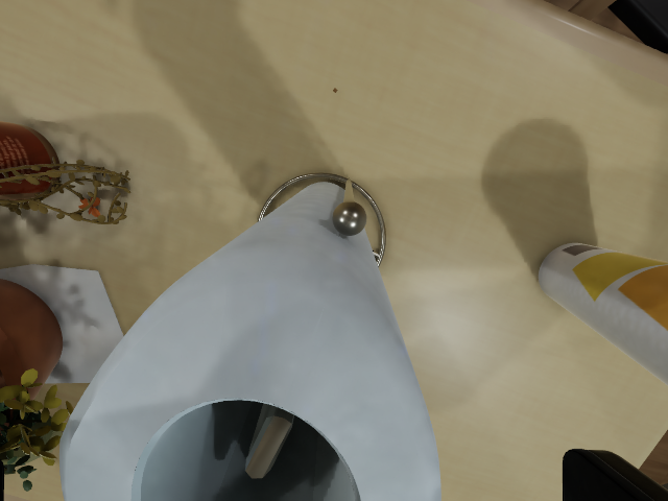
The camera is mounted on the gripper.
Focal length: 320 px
(1) How far do I shift left or right to line up with the paper towel holder @ column 348, row 217? In centimetres, please.
Solution: Right by 1.1cm.
(2) How far do I shift left or right to line up with the spot at column 431, row 188? In centimetres, please.
Solution: Right by 9.9cm.
(3) How far do I shift left or right to line up with the spot at column 183, row 201? In centimetres, please.
Solution: Left by 15.1cm.
(4) What forward advance puts the fingertips level with the paper towel holder @ column 348, row 217? In centimetres, please.
Solution: Around 2.6cm.
